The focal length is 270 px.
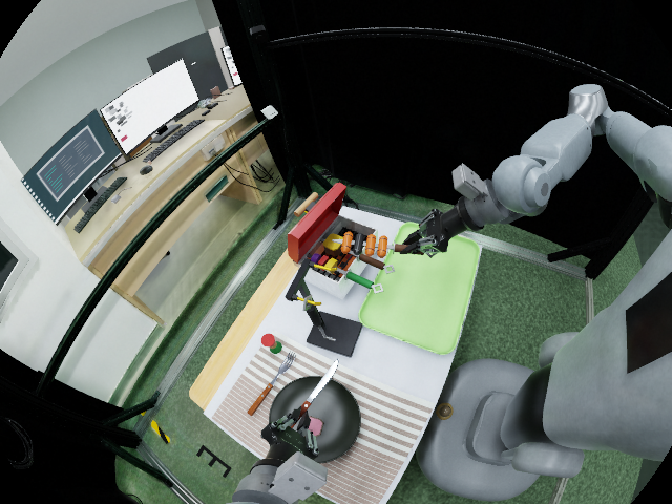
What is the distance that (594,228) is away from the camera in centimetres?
106.1

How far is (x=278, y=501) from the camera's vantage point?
194 mm

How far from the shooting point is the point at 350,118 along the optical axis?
56.88 inches

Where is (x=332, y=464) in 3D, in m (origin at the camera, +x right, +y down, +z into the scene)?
(-0.008, 0.464, 0.456)

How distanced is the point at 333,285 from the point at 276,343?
20.7cm

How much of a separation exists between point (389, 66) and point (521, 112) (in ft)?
2.21

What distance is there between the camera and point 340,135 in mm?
1608

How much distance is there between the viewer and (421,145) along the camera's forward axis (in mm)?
1423

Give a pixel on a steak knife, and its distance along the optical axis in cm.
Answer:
(318, 390), 45.8 cm

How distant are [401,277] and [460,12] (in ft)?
3.62

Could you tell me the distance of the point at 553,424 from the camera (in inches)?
8.79

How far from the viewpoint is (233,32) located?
101.7cm

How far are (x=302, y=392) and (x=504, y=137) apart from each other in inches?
54.84

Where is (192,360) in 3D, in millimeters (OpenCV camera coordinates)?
(-823, 624, 1297)

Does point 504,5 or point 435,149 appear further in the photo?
point 435,149

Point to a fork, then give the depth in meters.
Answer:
[252,408], 0.544 meters

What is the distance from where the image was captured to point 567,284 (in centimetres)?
118.8

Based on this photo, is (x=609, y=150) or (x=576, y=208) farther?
(x=576, y=208)

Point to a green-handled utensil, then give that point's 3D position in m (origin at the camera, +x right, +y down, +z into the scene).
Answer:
(363, 280), at (0.067, 0.069, 0.636)

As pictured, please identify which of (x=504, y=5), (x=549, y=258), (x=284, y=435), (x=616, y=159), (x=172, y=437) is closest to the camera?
(x=284, y=435)
